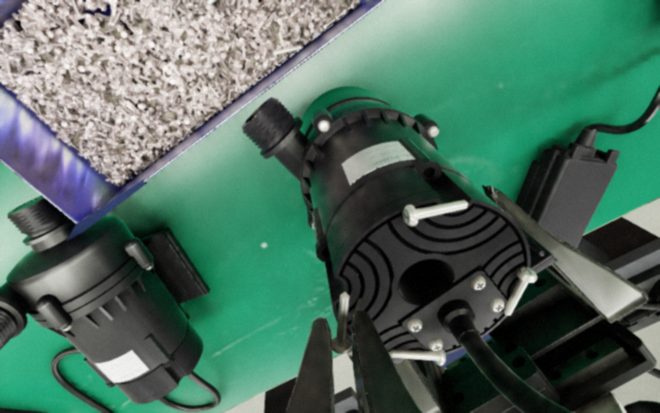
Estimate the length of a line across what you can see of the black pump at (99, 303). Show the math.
Physical span ≈ 10.1 cm
Edge pixels: (85, 362), (120, 219)
Span in pixels = √((120 - 85)² + (362 - 219)²) = 147 px
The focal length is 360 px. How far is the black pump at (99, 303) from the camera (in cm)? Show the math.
Distance from the camera = focal length · physical span / span in pixels = 360 · 10.1 / 147 = 24.7 cm
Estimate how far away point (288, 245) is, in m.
0.312
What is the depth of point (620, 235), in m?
0.411
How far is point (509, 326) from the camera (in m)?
0.211
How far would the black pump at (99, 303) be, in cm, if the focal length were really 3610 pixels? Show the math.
Distance from the camera = focal length · physical span / span in pixels = 3610 · 10.1 / 147 = 248.0 cm
